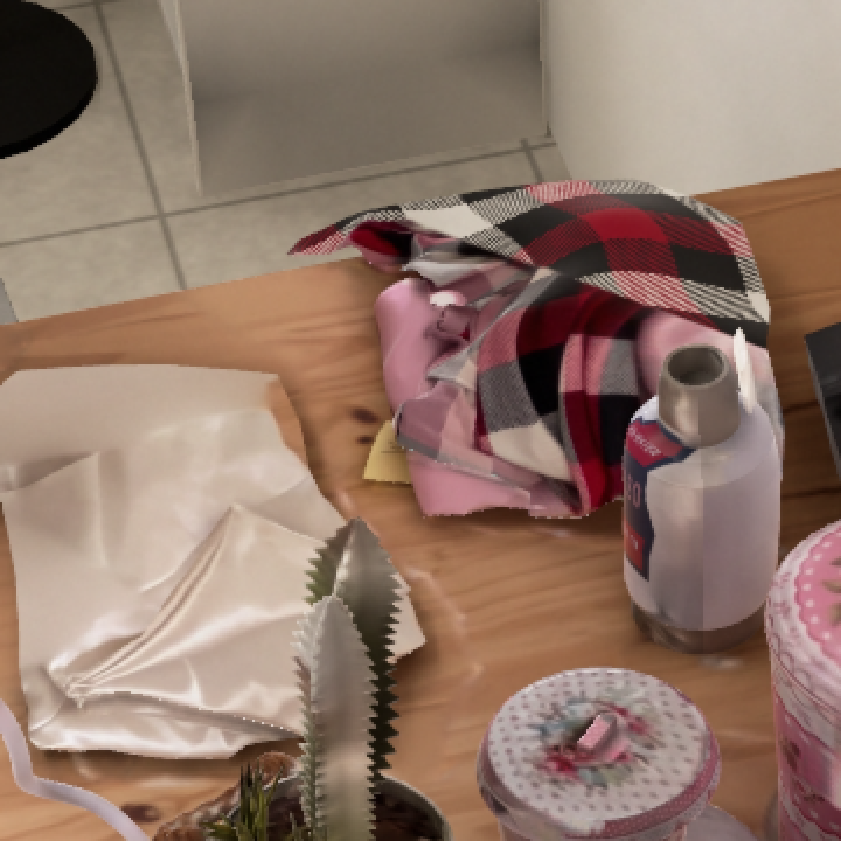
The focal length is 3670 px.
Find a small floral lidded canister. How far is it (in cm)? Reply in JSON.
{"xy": [540, 741], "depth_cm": 178.8}
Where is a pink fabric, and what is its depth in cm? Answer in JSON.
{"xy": [414, 337], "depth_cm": 216.0}
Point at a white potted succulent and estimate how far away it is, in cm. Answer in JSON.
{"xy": [351, 762], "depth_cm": 169.0}
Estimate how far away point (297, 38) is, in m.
3.434
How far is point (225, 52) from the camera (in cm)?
342.0
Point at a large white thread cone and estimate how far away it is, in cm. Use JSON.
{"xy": [690, 566], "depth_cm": 195.5}
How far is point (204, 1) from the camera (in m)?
3.375
